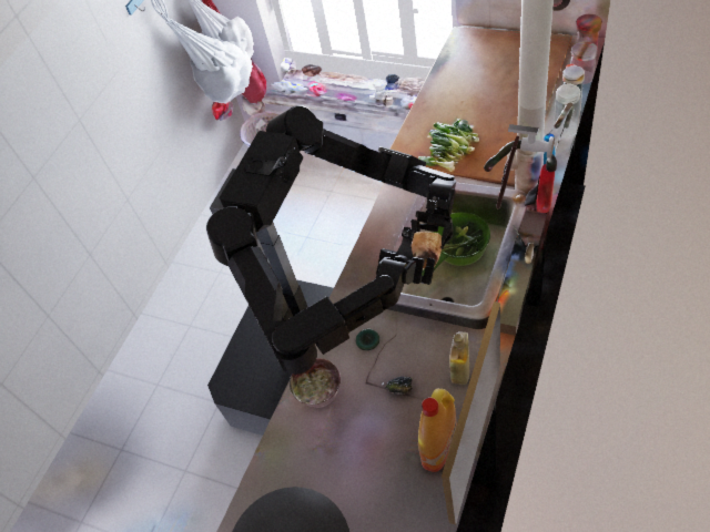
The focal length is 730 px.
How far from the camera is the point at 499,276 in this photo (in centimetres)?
210.0

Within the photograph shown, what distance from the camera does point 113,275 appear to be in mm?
3088

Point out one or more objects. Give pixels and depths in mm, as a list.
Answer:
- food scraps (323, 381): 1969 mm
- red bottle (545, 193): 2166 mm

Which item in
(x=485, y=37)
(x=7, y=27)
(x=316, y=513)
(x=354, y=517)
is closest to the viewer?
(x=316, y=513)

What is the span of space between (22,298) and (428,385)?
5.088 feet

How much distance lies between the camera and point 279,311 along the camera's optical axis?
177.7 centimetres

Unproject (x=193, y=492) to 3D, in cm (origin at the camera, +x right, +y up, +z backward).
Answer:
(-61.7, -86.7, -278.1)

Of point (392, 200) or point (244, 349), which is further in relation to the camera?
point (244, 349)

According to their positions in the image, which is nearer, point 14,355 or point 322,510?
point 322,510

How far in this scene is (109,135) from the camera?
289.1 cm

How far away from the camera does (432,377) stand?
6.588ft

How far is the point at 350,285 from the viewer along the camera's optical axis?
7.333 feet

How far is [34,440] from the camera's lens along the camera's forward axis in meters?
2.832

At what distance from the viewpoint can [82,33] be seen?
8.689 feet

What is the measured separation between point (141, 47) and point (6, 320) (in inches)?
47.74

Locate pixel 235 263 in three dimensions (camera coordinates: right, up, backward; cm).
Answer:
(-29.6, 0.7, -180.4)

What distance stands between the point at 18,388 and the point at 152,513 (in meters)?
0.685

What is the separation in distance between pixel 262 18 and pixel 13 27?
1.180m
